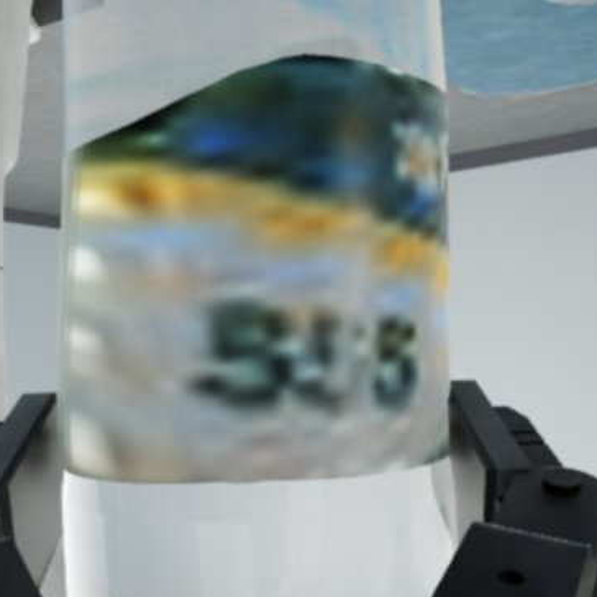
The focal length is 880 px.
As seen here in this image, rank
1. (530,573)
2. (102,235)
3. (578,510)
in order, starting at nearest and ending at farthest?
1. (530,573)
2. (578,510)
3. (102,235)

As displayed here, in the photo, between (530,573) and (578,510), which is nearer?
(530,573)

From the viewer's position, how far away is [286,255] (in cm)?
12.0

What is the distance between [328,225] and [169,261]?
0.023 metres

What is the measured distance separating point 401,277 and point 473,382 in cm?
3.1

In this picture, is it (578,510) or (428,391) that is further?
(428,391)

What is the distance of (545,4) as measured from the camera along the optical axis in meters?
0.478

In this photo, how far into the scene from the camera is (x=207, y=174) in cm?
12.0

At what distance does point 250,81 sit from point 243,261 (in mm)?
25

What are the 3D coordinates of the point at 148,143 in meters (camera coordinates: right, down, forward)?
(-0.021, -0.022, 0.124)

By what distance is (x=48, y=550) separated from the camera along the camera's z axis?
0.137 m

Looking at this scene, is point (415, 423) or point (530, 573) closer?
point (530, 573)

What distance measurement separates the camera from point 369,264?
0.125m

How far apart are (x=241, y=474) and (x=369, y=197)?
4.3 centimetres

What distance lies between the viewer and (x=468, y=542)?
0.091 metres

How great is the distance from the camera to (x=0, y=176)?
0.392 metres

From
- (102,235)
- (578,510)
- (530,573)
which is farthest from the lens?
(102,235)

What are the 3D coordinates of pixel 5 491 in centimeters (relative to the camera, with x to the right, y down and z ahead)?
(-3.9, 2.6, 11.7)

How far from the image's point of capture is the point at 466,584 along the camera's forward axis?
0.275 ft

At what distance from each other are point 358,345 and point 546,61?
0.500m

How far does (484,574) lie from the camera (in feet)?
0.280

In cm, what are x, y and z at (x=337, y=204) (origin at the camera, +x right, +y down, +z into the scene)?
(0.5, -1.3, 12.2)

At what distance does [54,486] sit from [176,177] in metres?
0.057
